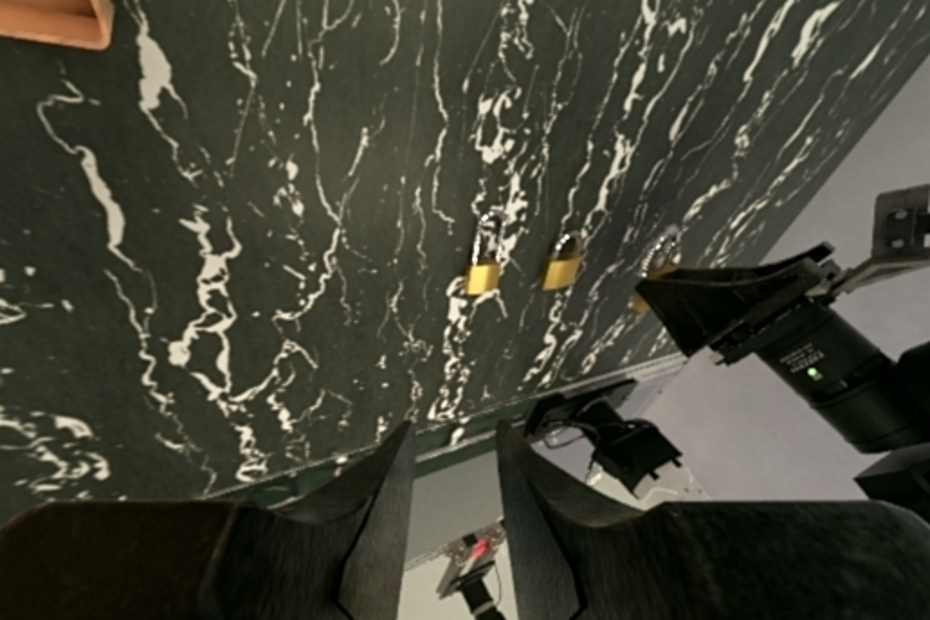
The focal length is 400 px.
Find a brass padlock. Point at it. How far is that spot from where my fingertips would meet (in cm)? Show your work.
Where the fingertips would meet: at (453, 415), depth ≈ 14.1 cm
Brass padlock: at (554, 276), depth ≈ 38.4 cm
Ahead = object depth − fingertip depth = 38.4 − 14.1 = 24.3 cm
Right of the fingertips ≈ 10.2 cm
Down from the fingertips ≈ -10.5 cm
Straight-line distance = √(ahead² + right² + down²) = √(24.3² + 10.2² + (-10.5)²) = 28.4 cm
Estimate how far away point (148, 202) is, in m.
0.209
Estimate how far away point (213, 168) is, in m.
0.211
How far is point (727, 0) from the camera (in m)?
0.279
